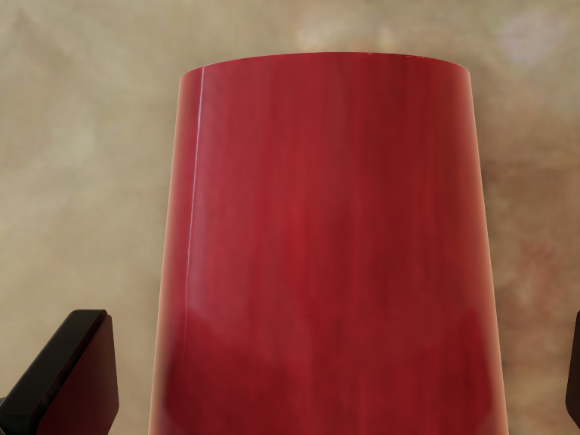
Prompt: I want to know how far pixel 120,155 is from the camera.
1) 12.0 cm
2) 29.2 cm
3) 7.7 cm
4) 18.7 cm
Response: 4

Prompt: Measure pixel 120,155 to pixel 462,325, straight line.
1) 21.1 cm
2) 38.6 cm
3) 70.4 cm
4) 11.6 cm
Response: 4

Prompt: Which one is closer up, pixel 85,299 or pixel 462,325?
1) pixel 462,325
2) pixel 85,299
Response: 1

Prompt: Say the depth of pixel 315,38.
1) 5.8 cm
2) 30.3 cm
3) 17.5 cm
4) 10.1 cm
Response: 3

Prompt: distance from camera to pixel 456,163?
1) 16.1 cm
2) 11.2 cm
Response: 2

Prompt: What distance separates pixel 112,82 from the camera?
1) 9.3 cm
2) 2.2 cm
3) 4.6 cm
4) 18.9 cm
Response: 4

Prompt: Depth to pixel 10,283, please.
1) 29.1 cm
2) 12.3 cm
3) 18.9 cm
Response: 3

